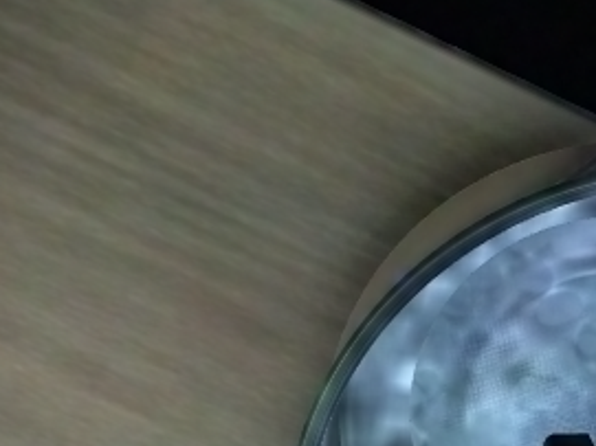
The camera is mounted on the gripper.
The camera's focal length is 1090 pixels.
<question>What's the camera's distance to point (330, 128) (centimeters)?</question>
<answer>That's 20.9 cm.</answer>
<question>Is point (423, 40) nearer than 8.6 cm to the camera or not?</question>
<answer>nope</answer>
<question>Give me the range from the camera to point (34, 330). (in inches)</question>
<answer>I'd say 8.8 in.</answer>
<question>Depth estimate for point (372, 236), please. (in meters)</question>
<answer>I'd say 0.213 m.</answer>
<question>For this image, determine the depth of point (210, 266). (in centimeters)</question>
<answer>I'd say 21.7 cm.</answer>
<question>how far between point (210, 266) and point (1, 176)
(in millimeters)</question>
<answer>Just about 43 mm.</answer>
